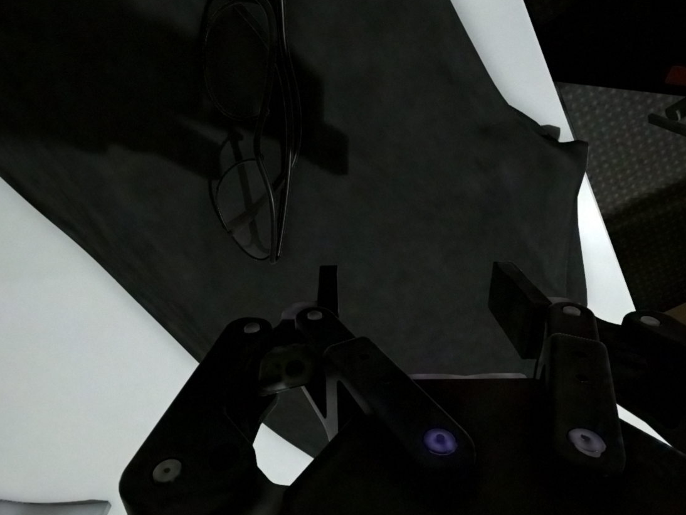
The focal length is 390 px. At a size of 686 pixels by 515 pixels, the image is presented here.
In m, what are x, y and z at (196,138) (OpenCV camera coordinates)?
(-0.080, -0.065, 0.214)

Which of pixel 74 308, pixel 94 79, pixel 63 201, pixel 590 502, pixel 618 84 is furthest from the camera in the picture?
pixel 618 84

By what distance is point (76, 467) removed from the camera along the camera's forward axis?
0.359 meters

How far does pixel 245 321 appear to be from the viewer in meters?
0.115

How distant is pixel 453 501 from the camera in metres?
0.066

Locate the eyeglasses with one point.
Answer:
[230, 65]

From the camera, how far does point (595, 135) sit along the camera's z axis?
1.180m

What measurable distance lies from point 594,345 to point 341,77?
6.65 inches

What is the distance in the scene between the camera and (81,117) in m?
0.203

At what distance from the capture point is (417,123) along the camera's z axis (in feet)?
0.712

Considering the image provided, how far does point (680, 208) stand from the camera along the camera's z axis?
1.299 m

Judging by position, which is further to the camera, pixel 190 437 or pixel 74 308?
pixel 74 308

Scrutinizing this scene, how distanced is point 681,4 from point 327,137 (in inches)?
42.39

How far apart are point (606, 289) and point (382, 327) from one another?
0.557 feet

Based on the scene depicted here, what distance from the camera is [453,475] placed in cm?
6.5

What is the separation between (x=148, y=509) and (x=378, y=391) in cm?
4.6

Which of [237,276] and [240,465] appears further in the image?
[237,276]

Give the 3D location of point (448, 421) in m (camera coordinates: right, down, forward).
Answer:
(0.019, 0.031, 0.074)
